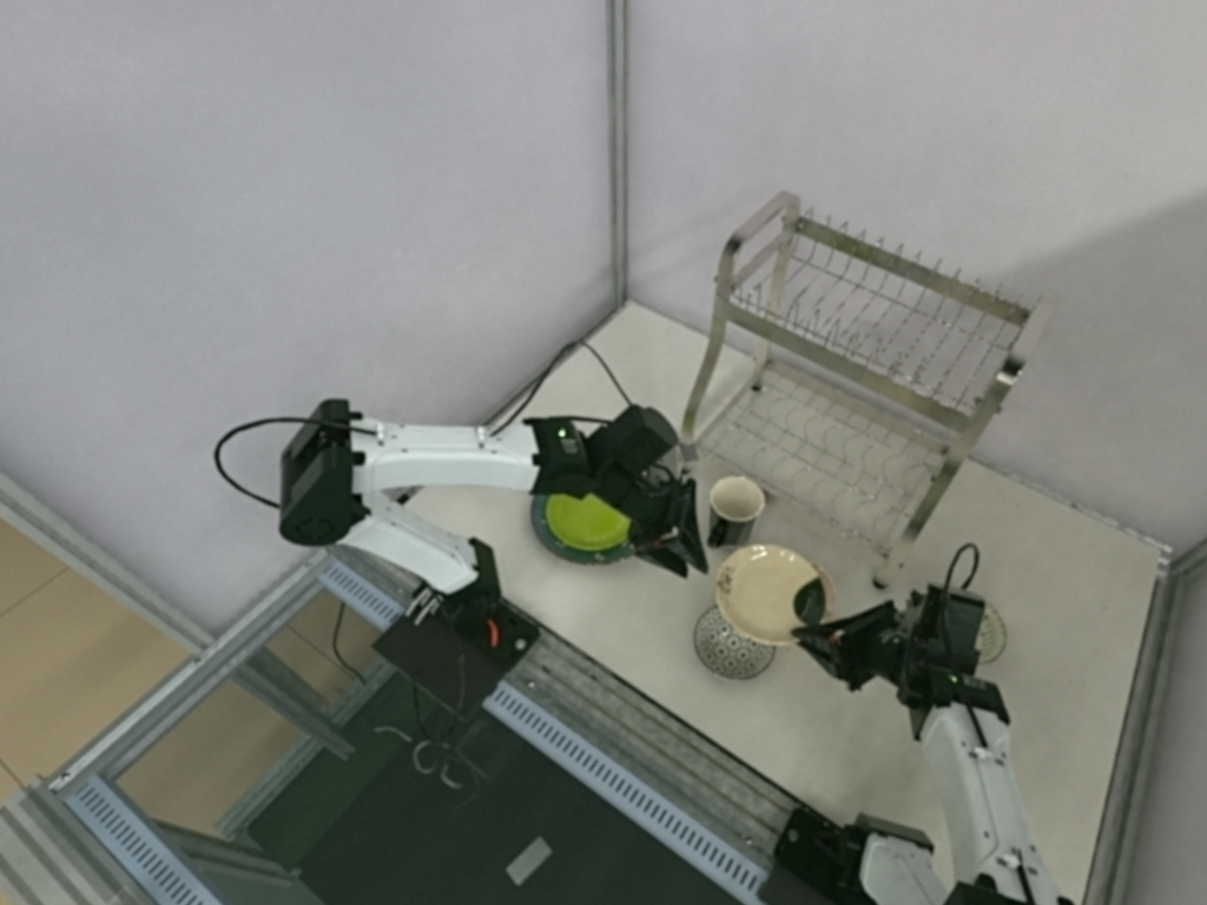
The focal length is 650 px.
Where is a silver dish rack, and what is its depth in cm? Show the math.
Pixel: (971, 298)
Edges: (713, 311), (973, 447)
Span in the image = √((973 − 713)² + (447 − 311)²) = 293 px
Physical span ≈ 38.5 cm
Distance = focal length × physical span ÷ span in the image = 650 × 38.5 ÷ 293 = 85.4 cm
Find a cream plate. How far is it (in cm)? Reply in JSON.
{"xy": [758, 605], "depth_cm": 87.3}
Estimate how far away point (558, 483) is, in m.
0.71
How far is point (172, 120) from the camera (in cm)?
62.1
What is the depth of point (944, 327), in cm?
110.7
